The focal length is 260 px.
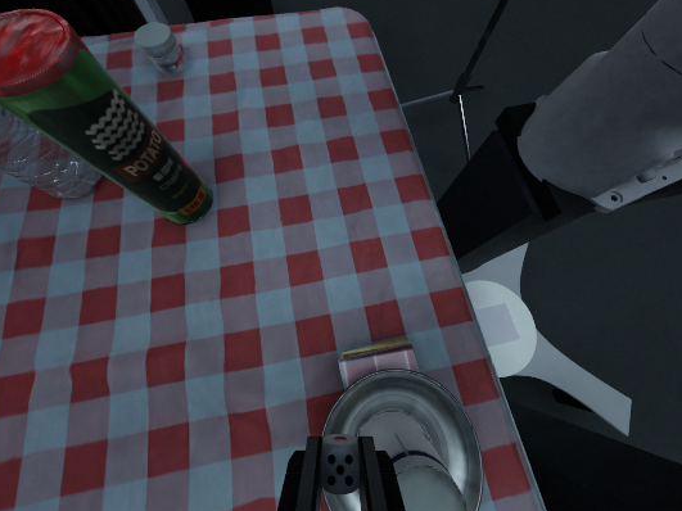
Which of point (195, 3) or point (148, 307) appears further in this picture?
point (195, 3)

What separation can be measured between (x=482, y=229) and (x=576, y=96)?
221mm

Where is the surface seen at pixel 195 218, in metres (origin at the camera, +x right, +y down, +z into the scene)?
(-0.186, -0.048, 0.331)

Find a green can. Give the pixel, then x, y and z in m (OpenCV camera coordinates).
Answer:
(87, 102), at (-0.174, -0.106, 0.174)

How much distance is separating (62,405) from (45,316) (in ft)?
0.333

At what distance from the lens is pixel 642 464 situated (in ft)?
1.291

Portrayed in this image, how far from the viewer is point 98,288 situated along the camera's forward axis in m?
0.309

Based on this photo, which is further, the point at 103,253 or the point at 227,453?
the point at 103,253

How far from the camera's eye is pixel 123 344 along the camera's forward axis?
29.0 centimetres

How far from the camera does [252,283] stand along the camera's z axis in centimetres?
31.4

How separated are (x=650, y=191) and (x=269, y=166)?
49.2 cm

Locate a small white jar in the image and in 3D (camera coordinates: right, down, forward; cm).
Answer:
[171, 60], at (-26.1, -30.1, 38.9)

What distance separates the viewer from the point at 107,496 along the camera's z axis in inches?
9.96

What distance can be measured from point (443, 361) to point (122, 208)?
0.442 meters

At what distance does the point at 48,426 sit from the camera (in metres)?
0.268

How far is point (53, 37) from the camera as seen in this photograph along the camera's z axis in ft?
0.516

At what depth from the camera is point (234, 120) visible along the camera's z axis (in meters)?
0.382

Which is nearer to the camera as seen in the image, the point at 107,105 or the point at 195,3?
the point at 107,105

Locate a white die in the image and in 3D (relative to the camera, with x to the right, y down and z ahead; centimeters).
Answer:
(342, 466), at (0.1, 9.1, 11.6)

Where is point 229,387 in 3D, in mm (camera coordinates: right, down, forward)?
(-117, 137, 277)
